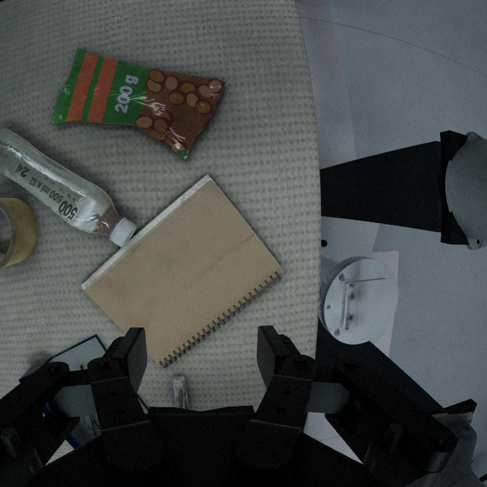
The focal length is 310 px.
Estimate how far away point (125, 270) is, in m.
0.360
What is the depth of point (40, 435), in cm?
8.0
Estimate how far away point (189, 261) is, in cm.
35.9
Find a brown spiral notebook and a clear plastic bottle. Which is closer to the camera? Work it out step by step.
Brown spiral notebook: at (214, 251), depth ~ 35.7 cm
Clear plastic bottle: at (70, 204), depth ~ 30.6 cm
Depths: 30.6 < 35.7
Closer: clear plastic bottle
